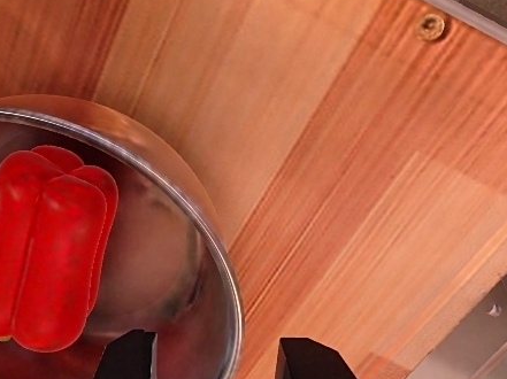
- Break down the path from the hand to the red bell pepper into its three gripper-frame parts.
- 4.3 cm to the left / 2.1 cm up / 3.7 cm forward
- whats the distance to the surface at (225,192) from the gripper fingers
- 6.6 cm
